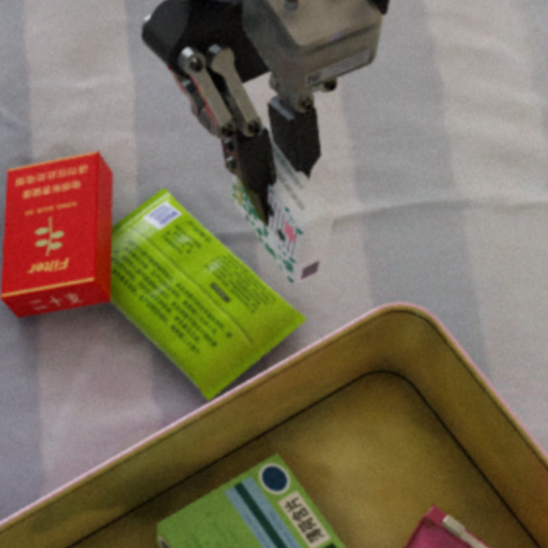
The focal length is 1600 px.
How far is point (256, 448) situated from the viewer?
80.1 centimetres

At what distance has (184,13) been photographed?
2.119ft

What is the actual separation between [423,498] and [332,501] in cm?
4.6

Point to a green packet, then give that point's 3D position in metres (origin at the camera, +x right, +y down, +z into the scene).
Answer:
(226, 314), at (-0.024, 0.021, 0.817)

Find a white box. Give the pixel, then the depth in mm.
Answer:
(295,214), 709 mm

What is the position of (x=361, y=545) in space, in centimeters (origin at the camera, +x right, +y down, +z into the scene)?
(4.3, 13.2, 77.7)

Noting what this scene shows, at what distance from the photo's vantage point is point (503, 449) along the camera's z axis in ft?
2.525

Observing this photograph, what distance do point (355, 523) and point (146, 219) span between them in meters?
0.197

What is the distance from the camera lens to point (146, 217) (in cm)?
85.0

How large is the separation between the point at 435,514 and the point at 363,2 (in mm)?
246

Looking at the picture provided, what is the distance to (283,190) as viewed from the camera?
2.343 feet

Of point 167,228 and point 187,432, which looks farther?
point 167,228

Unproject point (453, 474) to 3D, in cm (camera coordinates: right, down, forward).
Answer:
(9.0, 10.1, 80.0)

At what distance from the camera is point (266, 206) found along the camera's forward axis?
2.386 feet

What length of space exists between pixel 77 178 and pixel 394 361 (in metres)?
0.191

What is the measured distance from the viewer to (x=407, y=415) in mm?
815

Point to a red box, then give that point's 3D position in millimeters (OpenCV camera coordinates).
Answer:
(58,231), at (-111, -22, 824)

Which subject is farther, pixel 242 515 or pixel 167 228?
pixel 167 228

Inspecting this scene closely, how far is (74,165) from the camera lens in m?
0.842
